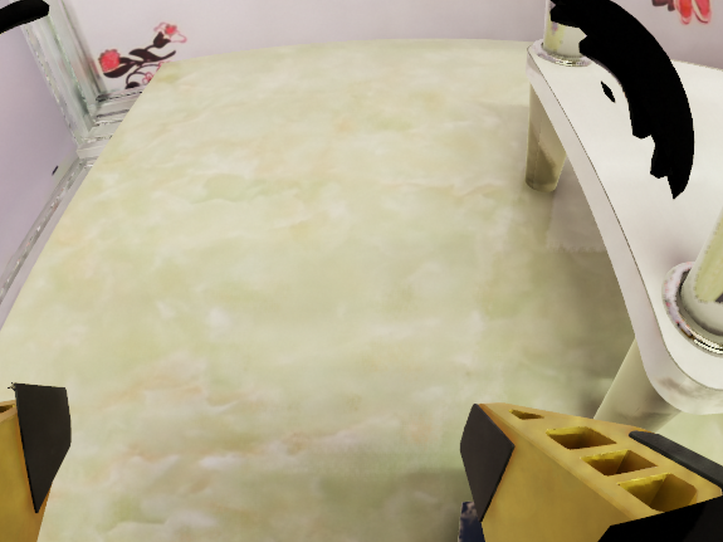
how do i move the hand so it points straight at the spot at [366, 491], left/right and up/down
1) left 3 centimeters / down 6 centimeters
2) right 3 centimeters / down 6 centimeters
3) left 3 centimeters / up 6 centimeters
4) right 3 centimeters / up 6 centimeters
2) right 3 centimeters / down 6 centimeters

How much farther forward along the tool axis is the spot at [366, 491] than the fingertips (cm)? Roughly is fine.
4 centimeters.

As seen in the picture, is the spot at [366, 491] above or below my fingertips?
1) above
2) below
2) below

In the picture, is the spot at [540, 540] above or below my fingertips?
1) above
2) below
2) below

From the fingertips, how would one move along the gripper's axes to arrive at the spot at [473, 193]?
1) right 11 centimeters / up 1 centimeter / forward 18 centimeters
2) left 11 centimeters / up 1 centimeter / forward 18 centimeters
1) right 11 centimeters / up 1 centimeter / forward 18 centimeters

